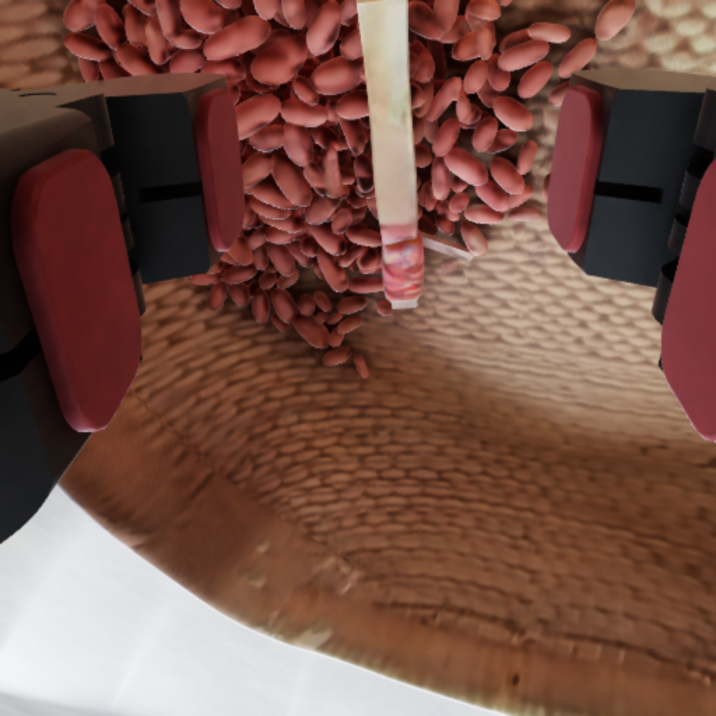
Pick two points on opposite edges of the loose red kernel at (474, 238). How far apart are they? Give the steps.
True span ≈ 1.6 cm
Endpoints: (466, 222), (483, 255)
Span in the image = √((483 − 466)² + (255 − 222)²) = 37 px
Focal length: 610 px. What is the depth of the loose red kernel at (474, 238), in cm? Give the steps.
Depth = focal length × true span ÷ span in the image = 610 × 1.6 ÷ 37 = 26.4 cm
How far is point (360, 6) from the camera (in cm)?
17.3
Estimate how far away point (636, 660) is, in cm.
29.7
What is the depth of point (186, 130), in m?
0.123
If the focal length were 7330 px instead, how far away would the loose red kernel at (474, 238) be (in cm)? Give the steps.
Depth = focal length × true span ÷ span in the image = 7330 × 1.6 ÷ 37 = 317.0 cm
